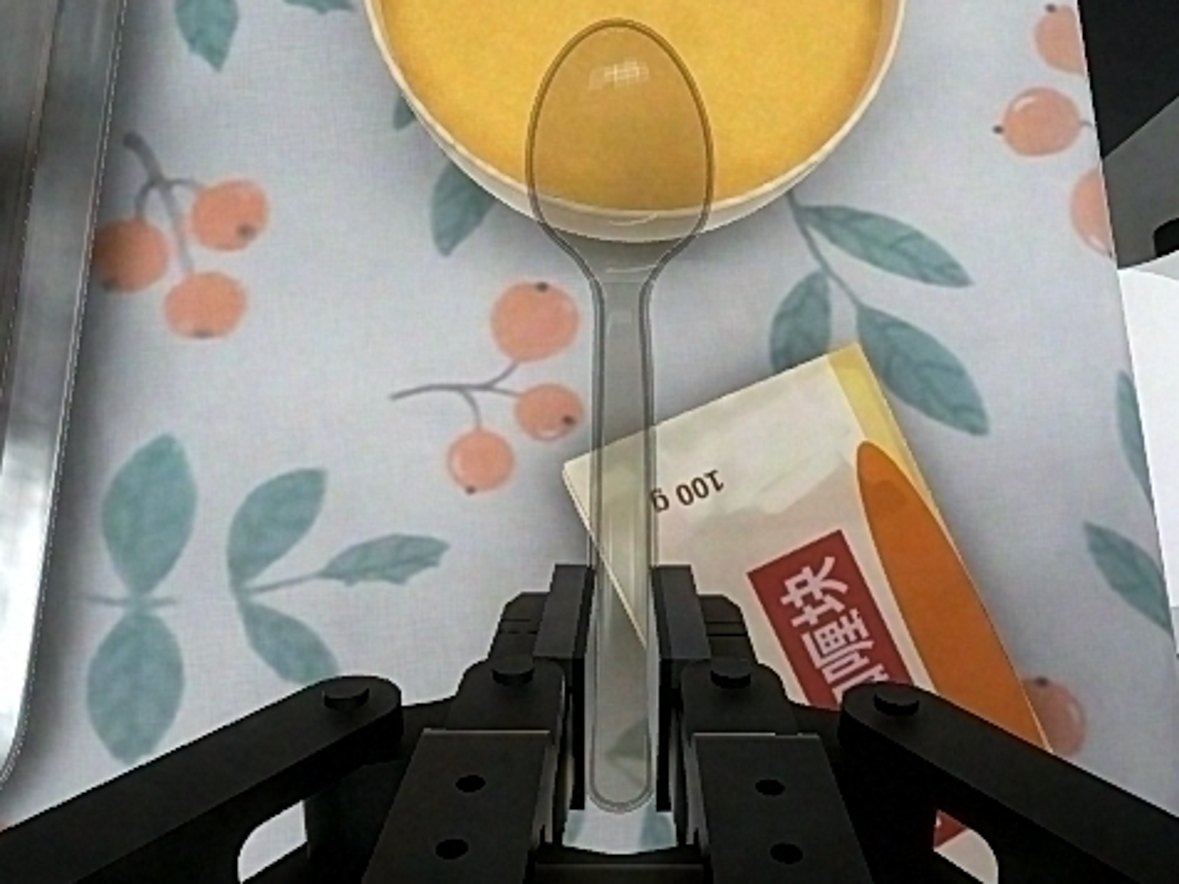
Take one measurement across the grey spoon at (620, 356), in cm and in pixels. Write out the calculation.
True span: about 13.4 cm
Edge pixels: (620, 17), (620, 814)
Apparent span = 814 - 17 = 797 px
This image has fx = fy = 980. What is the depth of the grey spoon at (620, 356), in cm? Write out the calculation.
Distance = focal length * true span / apparent span = 980 * 13.4 / 797 = 16.5 cm
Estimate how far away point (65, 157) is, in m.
0.231
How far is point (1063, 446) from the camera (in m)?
0.258
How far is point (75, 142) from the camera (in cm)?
23.2
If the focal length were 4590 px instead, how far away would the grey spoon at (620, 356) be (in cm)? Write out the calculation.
Distance = focal length * true span / apparent span = 4590 * 13.4 / 797 = 77.2 cm
